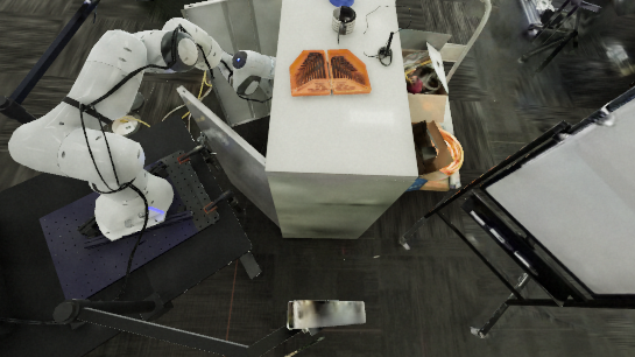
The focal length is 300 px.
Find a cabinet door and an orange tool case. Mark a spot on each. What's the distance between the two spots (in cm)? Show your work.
Cabinet door: pixel (238, 145), depth ≈ 95.3 cm
Orange tool case: pixel (310, 81), depth ≈ 98.7 cm
Offset in the image plane ≈ 31.5 cm
Depth offset = 98.7 − 95.3 = 3.4 cm
Total distance = √(offset in the image plane² + depth offset²) = √(31.5² + 3.4²) = 31.7 cm
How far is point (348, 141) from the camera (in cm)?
92.4
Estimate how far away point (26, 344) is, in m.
0.800
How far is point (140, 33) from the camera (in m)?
0.771
